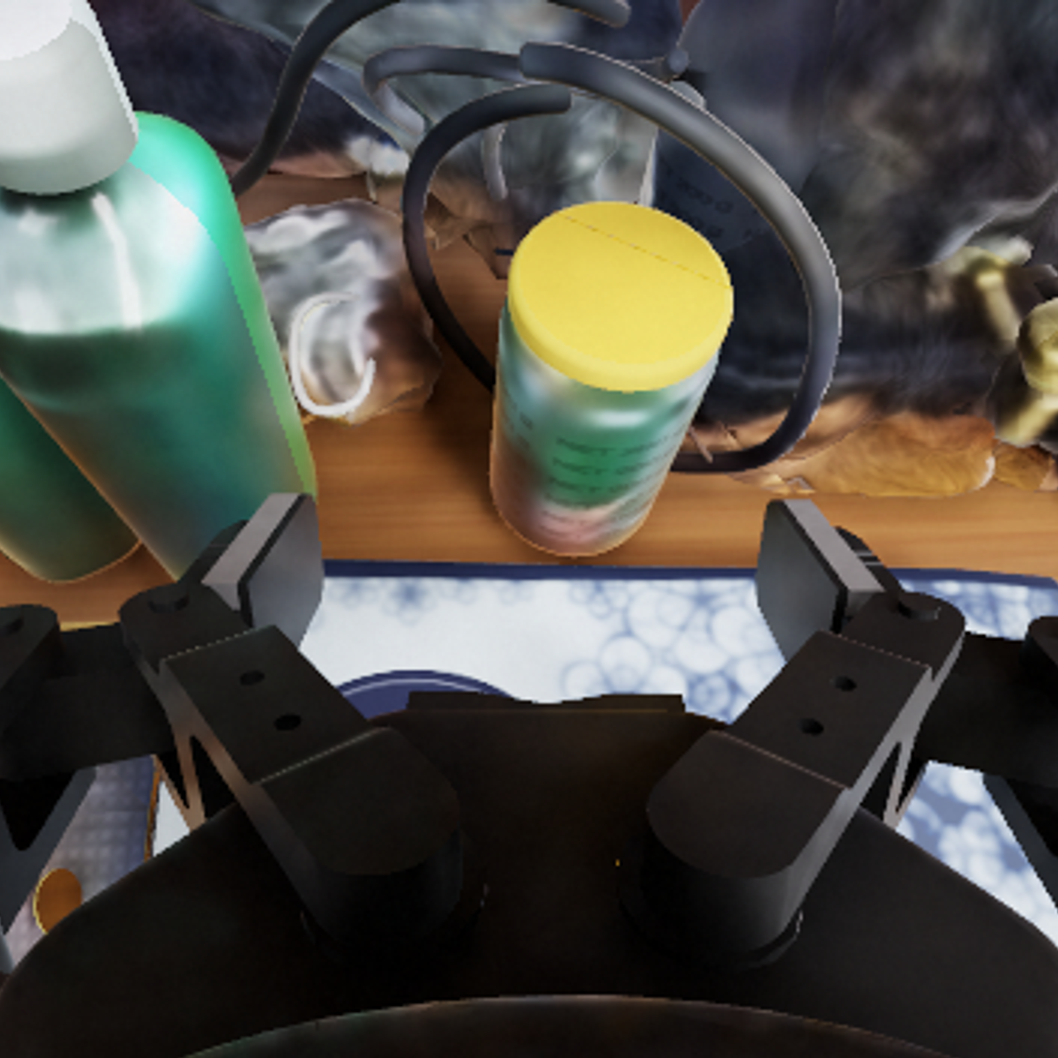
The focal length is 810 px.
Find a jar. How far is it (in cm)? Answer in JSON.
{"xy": [566, 503], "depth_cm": 27.9}
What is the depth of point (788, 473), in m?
0.341
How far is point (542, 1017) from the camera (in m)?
0.030
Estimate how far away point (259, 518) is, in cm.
13.3
